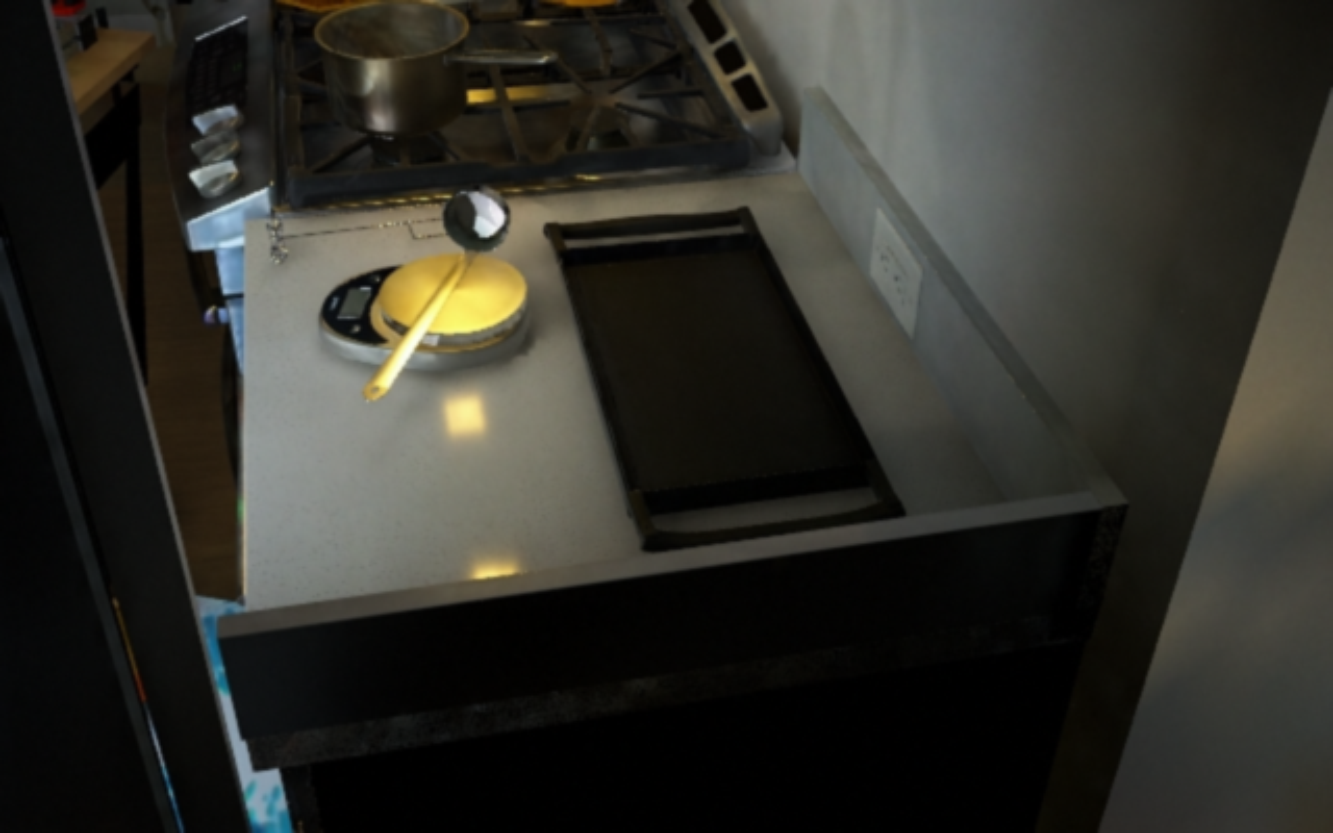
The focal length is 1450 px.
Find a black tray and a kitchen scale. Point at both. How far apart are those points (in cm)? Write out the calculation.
Black tray: at (723, 402), depth ≈ 130.3 cm
Kitchen scale: at (480, 340), depth ≈ 135.2 cm
Gap in the image plane ≈ 23.3 cm
Depth gap = 135.2 - 130.3 = 4.9 cm
Straight-line distance = √(gap in the image plane² + depth gap²) = √(23.3² + 4.9²) = 23.8 cm
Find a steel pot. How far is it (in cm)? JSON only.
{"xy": [390, 84], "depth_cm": 158.6}
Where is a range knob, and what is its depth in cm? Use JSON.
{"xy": [207, 175], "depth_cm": 159.1}
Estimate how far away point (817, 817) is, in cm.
121.6
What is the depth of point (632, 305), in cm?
142.9
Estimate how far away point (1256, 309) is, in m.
0.880
